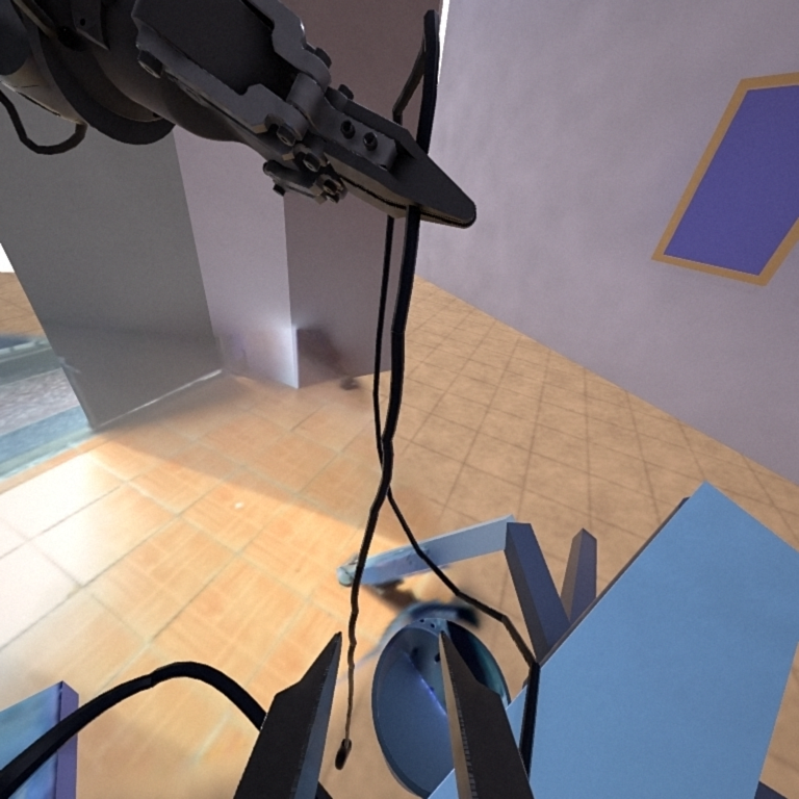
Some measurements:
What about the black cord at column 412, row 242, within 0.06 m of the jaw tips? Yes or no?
No.
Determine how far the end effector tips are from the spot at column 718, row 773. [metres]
0.189 m.
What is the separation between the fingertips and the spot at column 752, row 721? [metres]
0.222 m.
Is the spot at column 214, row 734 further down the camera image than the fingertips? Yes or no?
Yes.
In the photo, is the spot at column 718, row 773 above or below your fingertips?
Below.
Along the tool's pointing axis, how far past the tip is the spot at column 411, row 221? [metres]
0.008 m.
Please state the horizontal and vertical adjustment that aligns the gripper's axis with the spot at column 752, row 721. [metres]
Right: 0.198 m, down: 0.087 m.
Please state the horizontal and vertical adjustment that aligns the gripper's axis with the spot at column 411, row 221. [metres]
Right: 0.008 m, up: 0.162 m.
